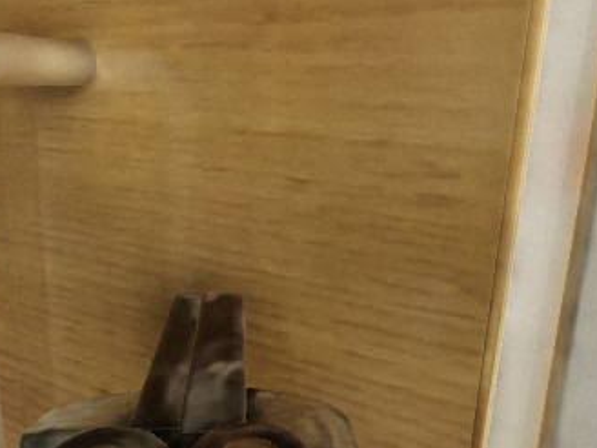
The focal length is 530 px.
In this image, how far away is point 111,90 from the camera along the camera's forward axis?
0.092m

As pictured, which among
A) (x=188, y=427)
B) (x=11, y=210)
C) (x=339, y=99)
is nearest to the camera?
(x=188, y=427)

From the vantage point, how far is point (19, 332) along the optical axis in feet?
0.378

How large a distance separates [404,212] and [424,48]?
0.073ft

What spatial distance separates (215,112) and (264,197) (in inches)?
0.64

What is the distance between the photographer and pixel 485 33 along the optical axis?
69 mm

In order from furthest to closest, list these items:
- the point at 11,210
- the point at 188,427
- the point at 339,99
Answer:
the point at 11,210 → the point at 339,99 → the point at 188,427

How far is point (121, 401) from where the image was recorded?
0.197 ft

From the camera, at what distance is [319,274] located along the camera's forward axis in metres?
0.084

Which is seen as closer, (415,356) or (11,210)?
(415,356)

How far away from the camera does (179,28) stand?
0.276ft

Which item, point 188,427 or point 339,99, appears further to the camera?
point 339,99

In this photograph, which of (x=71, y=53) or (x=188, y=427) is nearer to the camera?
(x=188, y=427)

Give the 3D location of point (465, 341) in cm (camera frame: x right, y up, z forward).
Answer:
(2.3, -1.7, 7.8)

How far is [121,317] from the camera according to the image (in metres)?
0.102

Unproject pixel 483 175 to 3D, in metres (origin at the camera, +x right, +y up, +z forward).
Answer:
(0.024, 0.006, 0.073)

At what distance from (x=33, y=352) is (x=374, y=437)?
0.253ft

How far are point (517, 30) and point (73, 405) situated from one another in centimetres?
7.0

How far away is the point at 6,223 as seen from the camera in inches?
4.30

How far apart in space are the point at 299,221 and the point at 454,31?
34 mm

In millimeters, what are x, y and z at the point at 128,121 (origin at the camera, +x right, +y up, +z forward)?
(-31, 18, 92)

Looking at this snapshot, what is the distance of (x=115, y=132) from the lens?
93 millimetres

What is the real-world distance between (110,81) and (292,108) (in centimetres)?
3.6
